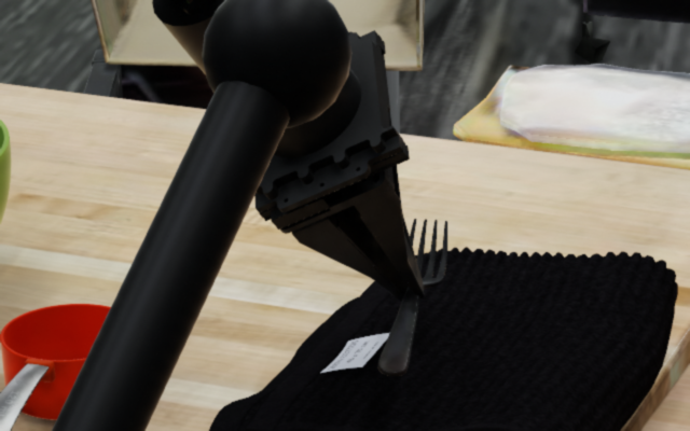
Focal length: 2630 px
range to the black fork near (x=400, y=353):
1.28 meters.
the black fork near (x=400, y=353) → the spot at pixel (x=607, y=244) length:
0.33 meters.
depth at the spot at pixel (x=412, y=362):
1.35 meters.
